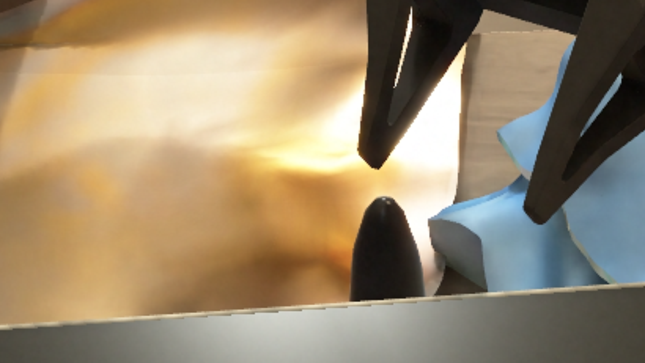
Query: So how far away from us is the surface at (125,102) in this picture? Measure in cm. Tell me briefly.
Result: That's 114.3cm.
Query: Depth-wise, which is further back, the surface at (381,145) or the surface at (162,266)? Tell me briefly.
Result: The surface at (162,266), it's more distant.
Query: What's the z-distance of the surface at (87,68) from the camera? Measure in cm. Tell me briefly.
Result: I'd say 116.9cm.
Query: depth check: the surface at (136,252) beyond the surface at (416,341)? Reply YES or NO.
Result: YES.
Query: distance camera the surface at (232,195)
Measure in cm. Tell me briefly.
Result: Roughly 107.4cm from the viewpoint.
